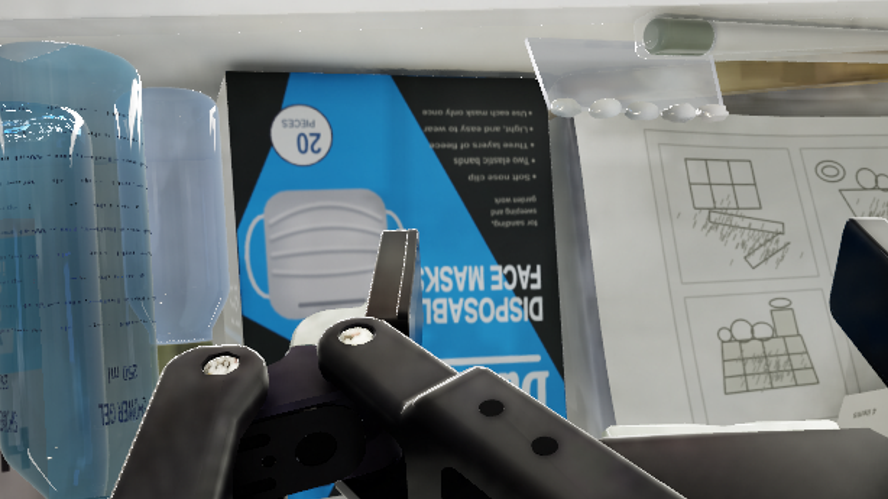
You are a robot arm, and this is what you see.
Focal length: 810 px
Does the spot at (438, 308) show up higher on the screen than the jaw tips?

no

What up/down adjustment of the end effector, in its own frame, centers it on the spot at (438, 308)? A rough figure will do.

down by 9 cm

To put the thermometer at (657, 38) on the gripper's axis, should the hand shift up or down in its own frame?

up

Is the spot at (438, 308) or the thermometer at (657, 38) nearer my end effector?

the thermometer

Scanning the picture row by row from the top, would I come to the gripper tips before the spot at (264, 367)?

yes

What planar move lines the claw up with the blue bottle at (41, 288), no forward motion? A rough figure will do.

left by 16 cm / down by 5 cm

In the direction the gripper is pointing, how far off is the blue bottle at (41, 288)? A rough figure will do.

approximately 6 cm

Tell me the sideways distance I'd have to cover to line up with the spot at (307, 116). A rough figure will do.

left by 9 cm

